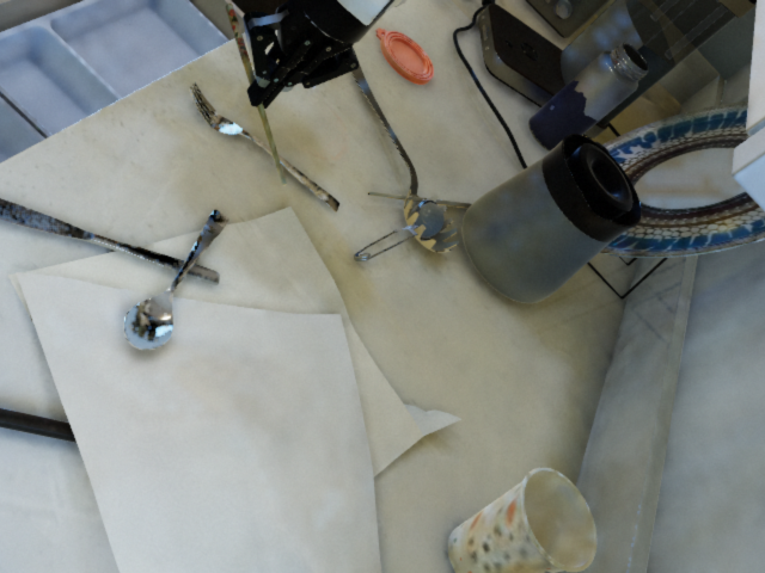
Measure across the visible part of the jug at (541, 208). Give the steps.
Actual size ≈ 13.6 cm
Edge pixels: (516, 175), (584, 265)
Size in the image = √((584 - 516)² + (265 - 175)²) = 113 px
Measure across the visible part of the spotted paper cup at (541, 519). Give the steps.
Actual size ≈ 11.0 cm
Edge pixels: (467, 519), (593, 519)
Size in the image = 593 - 467 = 126 px
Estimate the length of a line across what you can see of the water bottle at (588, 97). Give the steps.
Actual size ≈ 7.5 cm
Edge pixels: (572, 79), (604, 115)
Size in the image = √((604 - 572)² + (115 - 79)²) = 48 px
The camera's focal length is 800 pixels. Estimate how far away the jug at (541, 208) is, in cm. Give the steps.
Distance from the camera = focal length · actual size / size in the image = 800 · 13.6 / 113 = 96.3 cm
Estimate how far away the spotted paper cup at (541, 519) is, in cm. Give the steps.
Distance from the camera = focal length · actual size / size in the image = 800 · 11.0 / 126 = 69.8 cm
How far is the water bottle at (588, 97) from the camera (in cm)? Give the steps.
Distance from the camera = focal length · actual size / size in the image = 800 · 7.5 / 48 = 125.0 cm
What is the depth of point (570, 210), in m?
0.899
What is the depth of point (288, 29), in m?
0.711
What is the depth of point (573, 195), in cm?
89.0
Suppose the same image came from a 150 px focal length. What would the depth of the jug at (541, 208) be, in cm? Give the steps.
Distance from the camera = focal length · actual size / size in the image = 150 · 13.6 / 113 = 18.1 cm
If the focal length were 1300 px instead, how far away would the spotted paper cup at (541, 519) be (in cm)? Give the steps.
Distance from the camera = focal length · actual size / size in the image = 1300 · 11.0 / 126 = 113.5 cm
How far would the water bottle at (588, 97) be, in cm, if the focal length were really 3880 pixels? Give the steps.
Distance from the camera = focal length · actual size / size in the image = 3880 · 7.5 / 48 = 606.2 cm
